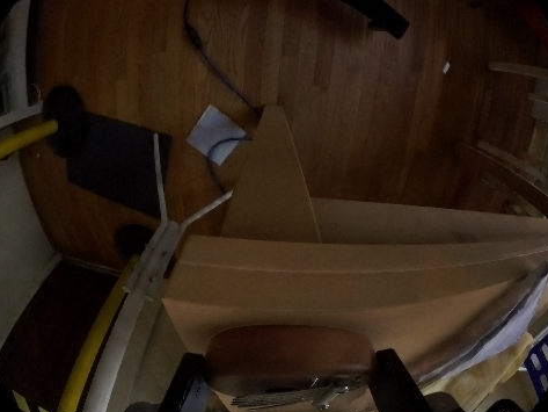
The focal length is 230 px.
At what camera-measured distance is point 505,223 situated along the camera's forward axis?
154 millimetres

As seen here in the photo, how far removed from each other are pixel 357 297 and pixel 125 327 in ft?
1.44

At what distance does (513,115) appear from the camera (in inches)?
24.60

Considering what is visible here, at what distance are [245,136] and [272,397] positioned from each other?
30.63 inches

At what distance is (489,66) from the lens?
1.741 feet

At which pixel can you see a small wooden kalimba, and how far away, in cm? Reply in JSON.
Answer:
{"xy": [276, 364], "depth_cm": 5.5}

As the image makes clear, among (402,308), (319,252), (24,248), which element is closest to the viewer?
(402,308)

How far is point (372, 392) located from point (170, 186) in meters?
0.94

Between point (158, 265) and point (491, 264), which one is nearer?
point (491, 264)

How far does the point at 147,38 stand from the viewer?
22.13 inches

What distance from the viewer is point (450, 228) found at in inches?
5.55

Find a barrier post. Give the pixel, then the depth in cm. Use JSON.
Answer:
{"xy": [55, 129], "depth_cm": 62.2}

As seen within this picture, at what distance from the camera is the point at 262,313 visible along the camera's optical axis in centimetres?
6.7

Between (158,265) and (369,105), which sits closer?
(158,265)

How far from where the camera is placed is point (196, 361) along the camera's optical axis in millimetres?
63

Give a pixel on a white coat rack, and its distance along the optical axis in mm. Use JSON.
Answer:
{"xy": [121, 335], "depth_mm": 300}

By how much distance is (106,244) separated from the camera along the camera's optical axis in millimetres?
1045

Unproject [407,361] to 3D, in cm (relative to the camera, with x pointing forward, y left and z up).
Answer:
(10.7, -8.8, -10.3)

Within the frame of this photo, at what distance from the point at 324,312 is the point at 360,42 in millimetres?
825

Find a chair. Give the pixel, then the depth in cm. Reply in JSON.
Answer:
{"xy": [523, 166], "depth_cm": 47.1}

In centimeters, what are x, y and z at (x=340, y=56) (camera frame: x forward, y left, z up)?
(61.5, -21.8, 49.5)
